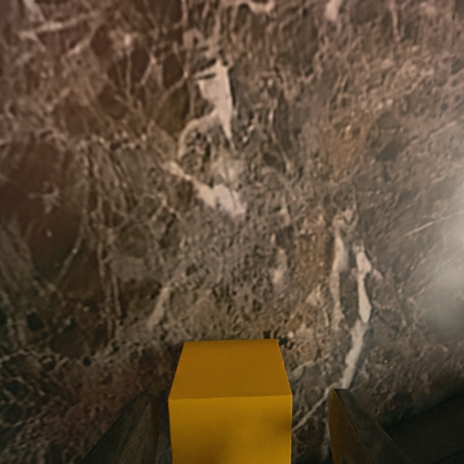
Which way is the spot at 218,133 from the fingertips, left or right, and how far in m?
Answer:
left by 0.006
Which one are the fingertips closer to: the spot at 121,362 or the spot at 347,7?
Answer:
spot at 121,362
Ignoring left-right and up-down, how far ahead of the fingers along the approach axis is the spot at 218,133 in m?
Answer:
0.042
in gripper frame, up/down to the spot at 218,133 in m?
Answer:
up by 0.070
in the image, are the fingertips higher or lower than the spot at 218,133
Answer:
lower
